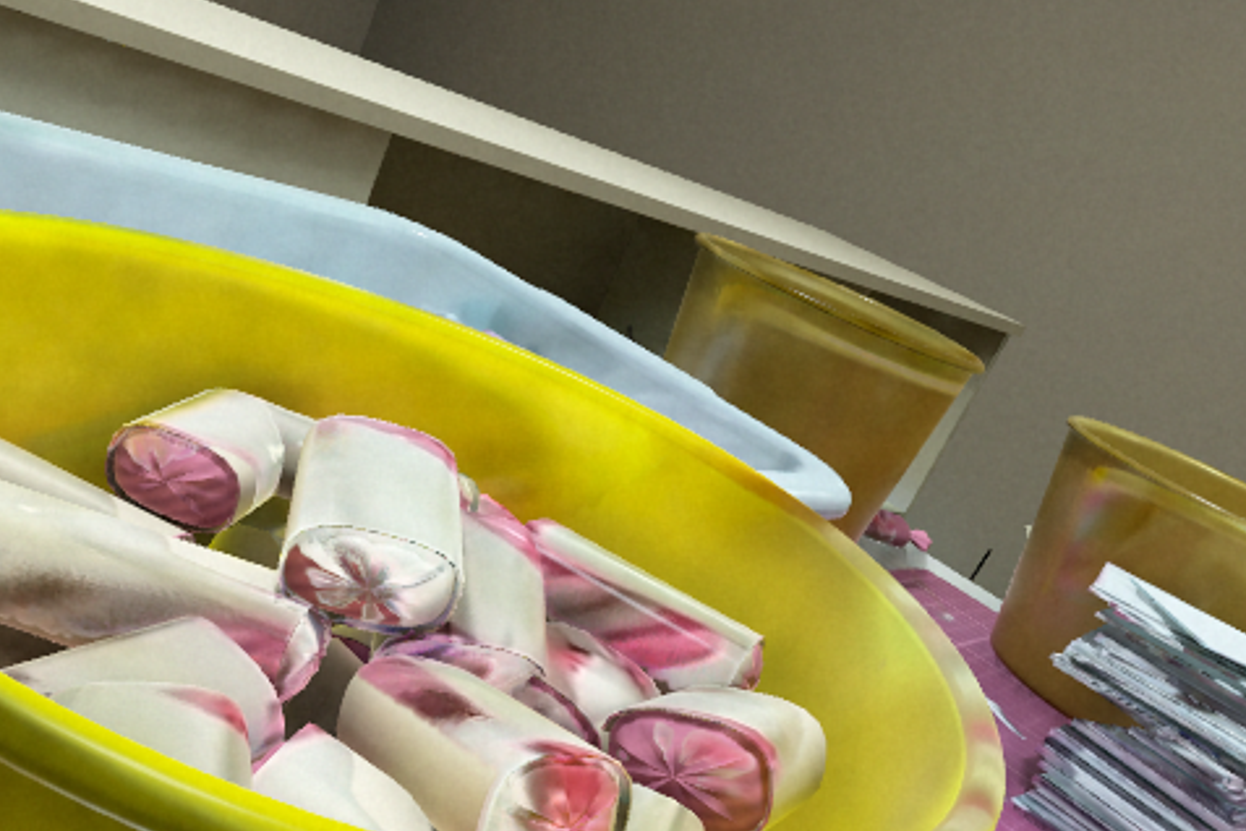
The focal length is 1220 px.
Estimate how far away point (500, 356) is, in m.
0.225
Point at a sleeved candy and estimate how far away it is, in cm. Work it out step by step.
Position in the image: (191, 474)
Edge pixels: (104, 459), (284, 459)
Apparent size = 284 - 104 = 180 px
Real size ≈ 2.8 cm
Distance from the camera = focal length × real size / apparent size = 1220 × 2.8 / 180 = 19.0 cm
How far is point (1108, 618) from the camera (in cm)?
43.2
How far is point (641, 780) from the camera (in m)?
0.153
